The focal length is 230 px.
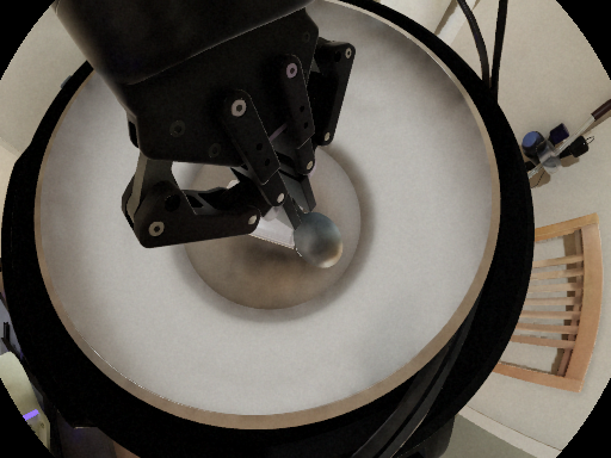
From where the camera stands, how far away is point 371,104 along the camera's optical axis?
0.158m

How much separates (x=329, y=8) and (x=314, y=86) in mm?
62

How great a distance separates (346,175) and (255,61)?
0.616 feet

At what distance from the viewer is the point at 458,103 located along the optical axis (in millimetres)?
89

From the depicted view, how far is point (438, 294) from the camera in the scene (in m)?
0.077

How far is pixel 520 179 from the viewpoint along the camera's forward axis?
0.077m

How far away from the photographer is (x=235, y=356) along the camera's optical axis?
9.9 centimetres

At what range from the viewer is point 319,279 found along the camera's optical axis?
21.4cm

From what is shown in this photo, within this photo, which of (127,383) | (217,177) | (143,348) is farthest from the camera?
(217,177)

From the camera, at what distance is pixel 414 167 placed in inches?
5.65

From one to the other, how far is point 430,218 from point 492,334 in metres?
0.074

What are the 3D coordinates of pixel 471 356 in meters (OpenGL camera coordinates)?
(0.063, -0.048, -0.064)

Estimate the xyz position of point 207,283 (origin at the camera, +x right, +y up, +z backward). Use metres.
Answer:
(-0.093, -0.051, -0.203)

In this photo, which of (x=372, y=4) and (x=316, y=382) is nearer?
(x=316, y=382)

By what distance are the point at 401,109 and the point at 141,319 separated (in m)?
0.198

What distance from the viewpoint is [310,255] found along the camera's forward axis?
0.561ft

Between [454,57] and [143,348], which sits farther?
[454,57]
